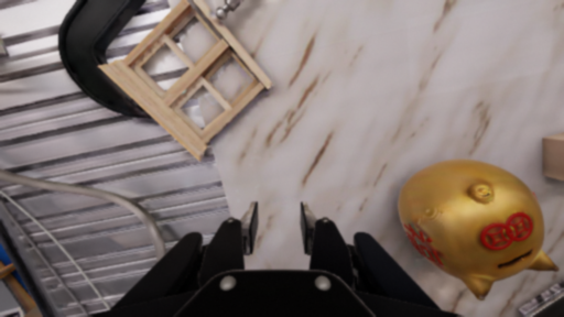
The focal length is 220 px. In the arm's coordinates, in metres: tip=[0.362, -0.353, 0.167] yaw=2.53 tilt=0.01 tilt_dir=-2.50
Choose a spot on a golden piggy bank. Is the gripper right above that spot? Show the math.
Golden piggy bank: at (489, 228)
Where the gripper would land: (280, 165)
Offset right in the image ≈ 0.202 m
Offset up in the image ≈ -0.033 m
Image right, in the arm's axes = (cos(yaw), sin(yaw)) = (cos(2.53), sin(2.53)) = (-0.819, 0.574)
Image up, in the arm's axes = (-sin(yaw), cos(yaw)) = (-0.574, -0.819)
Move = offset right · image right + offset up · image up = 0.202 · (-0.819, 0.574) + (-0.033) · (-0.574, -0.819) = (-0.146, 0.143) m
Target = tip + move = (0.362, -0.353) + (-0.146, 0.143) = (0.216, -0.210) m
Length of the move = √((-0.146)² + 0.143²) = 0.204 m
Lined up (within 0.02 m)? 0.204 ≥ 0.02, so no
